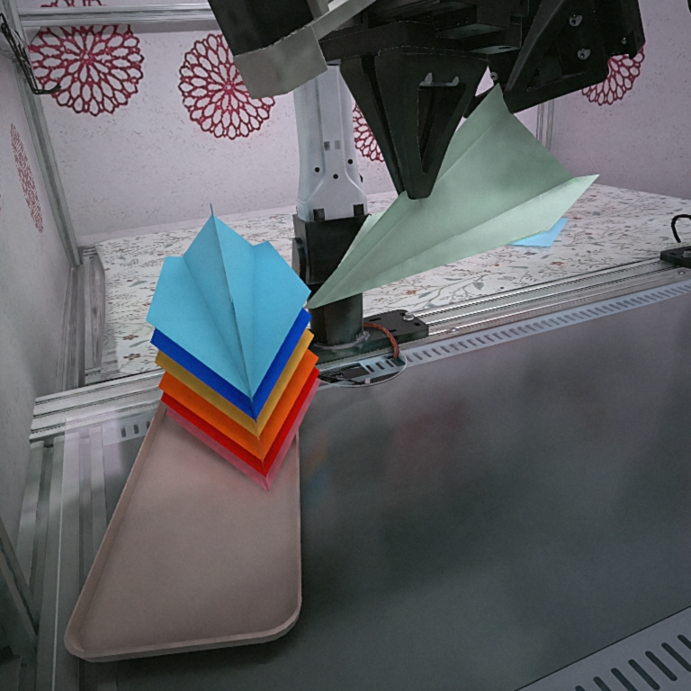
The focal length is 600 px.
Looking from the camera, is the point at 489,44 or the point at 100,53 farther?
the point at 100,53

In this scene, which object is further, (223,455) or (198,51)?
(198,51)

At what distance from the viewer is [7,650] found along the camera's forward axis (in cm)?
33.3

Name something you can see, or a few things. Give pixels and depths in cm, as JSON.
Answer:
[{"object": "pink tray", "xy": [189, 536], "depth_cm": 39.7}, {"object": "black wire rack", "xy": [5, 33], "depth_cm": 74.8}, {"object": "mint paper plane", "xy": [498, 183], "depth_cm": 37.1}, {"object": "light blue paper plane", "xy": [232, 321], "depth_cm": 47.4}]

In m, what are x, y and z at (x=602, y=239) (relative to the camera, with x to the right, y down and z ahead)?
(0.422, -0.174, 0.980)

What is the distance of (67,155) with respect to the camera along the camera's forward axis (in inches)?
47.30

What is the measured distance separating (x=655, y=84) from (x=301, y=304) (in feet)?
3.810

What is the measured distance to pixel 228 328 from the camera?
478 mm

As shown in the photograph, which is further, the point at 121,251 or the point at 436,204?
the point at 121,251

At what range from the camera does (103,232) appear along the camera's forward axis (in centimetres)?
127.6

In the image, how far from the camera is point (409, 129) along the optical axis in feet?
1.031

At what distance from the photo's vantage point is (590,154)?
1477 millimetres

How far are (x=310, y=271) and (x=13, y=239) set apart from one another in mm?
394

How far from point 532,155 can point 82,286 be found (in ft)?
3.098

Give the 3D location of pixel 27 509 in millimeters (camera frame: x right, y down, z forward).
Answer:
(-237, 122, 445)

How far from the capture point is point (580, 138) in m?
1.497

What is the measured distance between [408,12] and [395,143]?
0.062 m

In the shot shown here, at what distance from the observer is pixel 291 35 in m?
0.253
